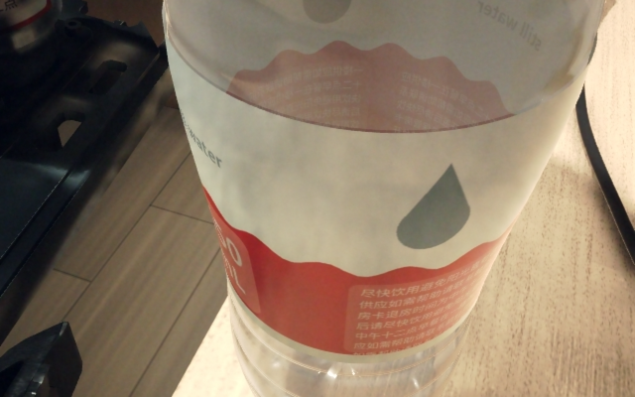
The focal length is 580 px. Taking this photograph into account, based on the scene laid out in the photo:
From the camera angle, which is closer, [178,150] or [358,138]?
[358,138]

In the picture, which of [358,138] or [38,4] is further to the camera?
[38,4]

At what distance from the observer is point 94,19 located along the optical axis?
303 mm

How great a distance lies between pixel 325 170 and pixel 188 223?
116.5cm

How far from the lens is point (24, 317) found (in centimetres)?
105.0

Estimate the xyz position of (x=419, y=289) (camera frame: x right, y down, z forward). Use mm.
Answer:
(17, 15, 97)

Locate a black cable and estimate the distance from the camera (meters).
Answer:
[601,177], 0.236 meters

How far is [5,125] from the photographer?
24.3cm

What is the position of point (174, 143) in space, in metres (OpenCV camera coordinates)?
(-0.341, -0.131, 1.377)

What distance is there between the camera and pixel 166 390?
95.8cm

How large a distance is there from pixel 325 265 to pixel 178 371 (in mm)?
964

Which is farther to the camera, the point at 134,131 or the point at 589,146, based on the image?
the point at 134,131

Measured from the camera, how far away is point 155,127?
141.6 cm

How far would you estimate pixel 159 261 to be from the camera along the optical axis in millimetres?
1139

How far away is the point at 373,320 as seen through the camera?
0.104 meters

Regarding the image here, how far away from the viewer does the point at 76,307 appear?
1.065m

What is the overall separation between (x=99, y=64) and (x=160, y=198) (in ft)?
3.295
